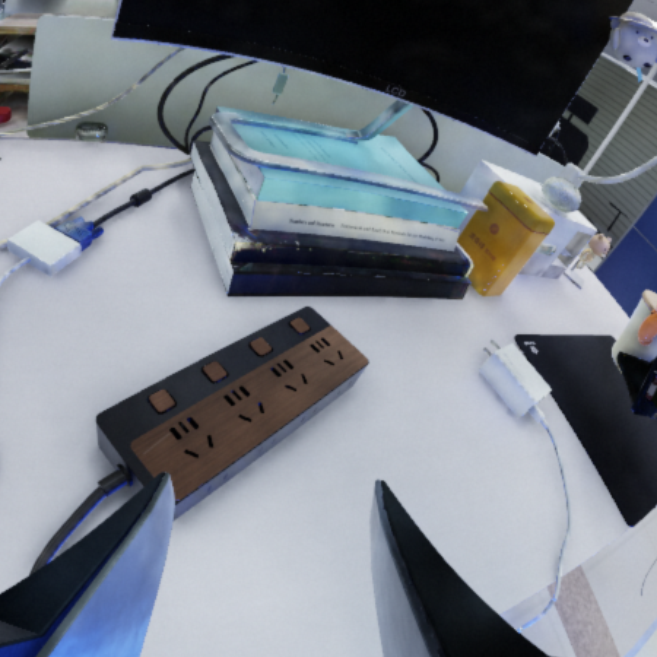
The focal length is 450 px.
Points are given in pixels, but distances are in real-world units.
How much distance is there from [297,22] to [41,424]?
1.145 feet

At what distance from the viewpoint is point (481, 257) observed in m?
0.540

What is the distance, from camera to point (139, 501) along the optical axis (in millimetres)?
87

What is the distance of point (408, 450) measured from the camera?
0.328 meters

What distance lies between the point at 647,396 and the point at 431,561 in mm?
360

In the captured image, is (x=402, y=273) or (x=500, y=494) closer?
(x=500, y=494)

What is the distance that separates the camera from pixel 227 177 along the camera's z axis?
41.4 centimetres

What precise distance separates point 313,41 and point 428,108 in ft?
0.497

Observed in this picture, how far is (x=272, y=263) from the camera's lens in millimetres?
379

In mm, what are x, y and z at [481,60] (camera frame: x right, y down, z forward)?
(159, -282, 390)

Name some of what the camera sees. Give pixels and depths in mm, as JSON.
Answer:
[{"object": "power strip", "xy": [203, 447], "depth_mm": 233}, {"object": "white book", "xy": [288, 213], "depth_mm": 378}, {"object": "dark book", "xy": [428, 286], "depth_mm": 477}]

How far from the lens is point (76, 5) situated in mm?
434

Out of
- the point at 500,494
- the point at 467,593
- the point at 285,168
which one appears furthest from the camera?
the point at 285,168

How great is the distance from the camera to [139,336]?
0.305m

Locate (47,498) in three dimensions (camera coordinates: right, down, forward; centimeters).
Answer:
(-15.7, 9.2, 20.0)

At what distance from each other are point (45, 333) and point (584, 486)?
497 mm

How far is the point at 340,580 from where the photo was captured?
23.6 cm

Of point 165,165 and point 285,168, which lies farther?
point 165,165
